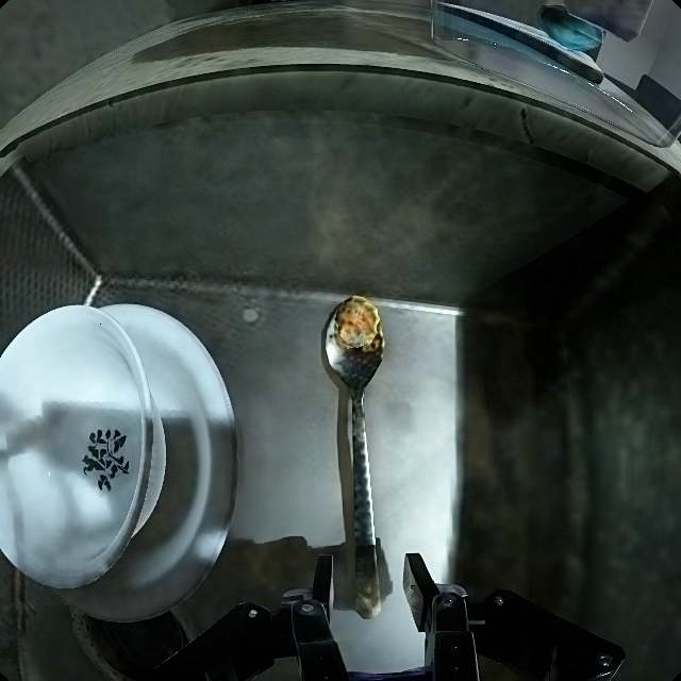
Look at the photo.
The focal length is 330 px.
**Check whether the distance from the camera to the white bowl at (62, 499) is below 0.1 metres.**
no

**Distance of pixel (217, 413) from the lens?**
Looks like 0.142 metres.

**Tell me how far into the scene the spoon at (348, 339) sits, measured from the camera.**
That's 0.197 metres.

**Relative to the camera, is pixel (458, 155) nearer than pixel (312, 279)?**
yes

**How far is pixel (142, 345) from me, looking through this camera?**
Estimated at 0.171 metres.

